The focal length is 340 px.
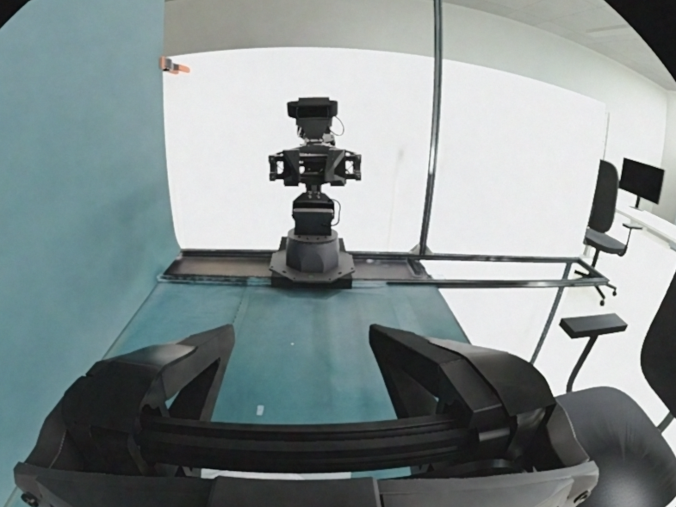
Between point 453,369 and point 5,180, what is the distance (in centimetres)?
51.0

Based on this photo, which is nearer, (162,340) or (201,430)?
(201,430)

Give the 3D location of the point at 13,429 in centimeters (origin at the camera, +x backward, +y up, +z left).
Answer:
(-25.7, -24.1, 42.5)

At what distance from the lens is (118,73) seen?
1.719 ft

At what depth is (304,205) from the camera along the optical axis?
80.4 cm

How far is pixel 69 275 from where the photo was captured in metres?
0.434

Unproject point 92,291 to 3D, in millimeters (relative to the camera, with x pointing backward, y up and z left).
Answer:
(-503, -69, 445)

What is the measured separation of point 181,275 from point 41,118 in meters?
0.510

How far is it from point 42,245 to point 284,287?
537mm

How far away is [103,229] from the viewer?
542 millimetres

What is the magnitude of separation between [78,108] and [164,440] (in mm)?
604

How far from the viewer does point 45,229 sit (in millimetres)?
371

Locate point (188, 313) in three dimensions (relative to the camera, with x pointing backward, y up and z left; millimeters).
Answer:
(-663, -129, 315)

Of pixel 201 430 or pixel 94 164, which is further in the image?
pixel 94 164

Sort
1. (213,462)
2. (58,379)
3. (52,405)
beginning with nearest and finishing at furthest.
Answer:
(213,462)
(52,405)
(58,379)

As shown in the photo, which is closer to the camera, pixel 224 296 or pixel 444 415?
pixel 444 415

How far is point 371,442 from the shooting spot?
0.075m

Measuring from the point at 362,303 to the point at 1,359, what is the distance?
0.688 meters

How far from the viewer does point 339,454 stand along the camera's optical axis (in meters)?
0.072

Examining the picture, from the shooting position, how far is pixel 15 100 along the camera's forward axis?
26.9cm

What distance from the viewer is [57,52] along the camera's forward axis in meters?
0.330

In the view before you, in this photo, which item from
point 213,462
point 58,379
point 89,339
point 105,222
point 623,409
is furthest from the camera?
point 623,409

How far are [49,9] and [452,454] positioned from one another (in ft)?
2.142
